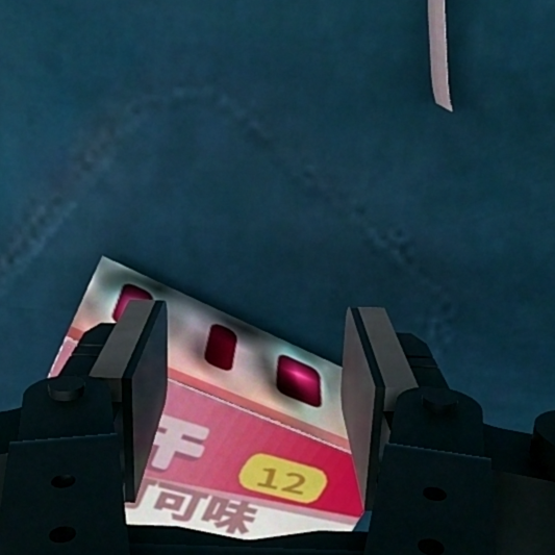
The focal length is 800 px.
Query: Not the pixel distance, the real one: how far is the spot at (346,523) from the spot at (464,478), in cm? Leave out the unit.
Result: 15.7
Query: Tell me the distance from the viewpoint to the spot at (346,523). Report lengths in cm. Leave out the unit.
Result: 23.5
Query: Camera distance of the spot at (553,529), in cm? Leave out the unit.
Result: 10.6
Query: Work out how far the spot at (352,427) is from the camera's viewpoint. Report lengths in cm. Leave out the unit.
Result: 14.2
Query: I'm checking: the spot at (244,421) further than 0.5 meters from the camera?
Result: No
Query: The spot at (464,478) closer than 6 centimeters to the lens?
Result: No
